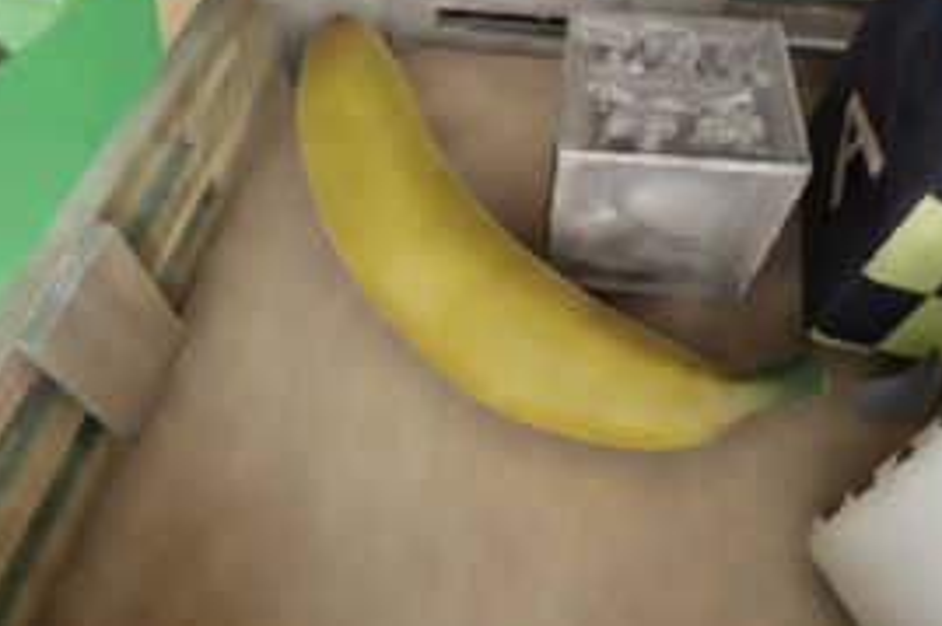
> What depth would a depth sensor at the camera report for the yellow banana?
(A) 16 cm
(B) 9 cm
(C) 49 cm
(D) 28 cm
(A)
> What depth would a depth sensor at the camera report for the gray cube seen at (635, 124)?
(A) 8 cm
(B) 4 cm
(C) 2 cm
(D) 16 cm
(D)
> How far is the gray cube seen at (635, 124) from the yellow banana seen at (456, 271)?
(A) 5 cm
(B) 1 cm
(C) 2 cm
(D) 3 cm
(A)
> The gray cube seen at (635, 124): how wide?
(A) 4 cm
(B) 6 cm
(B)
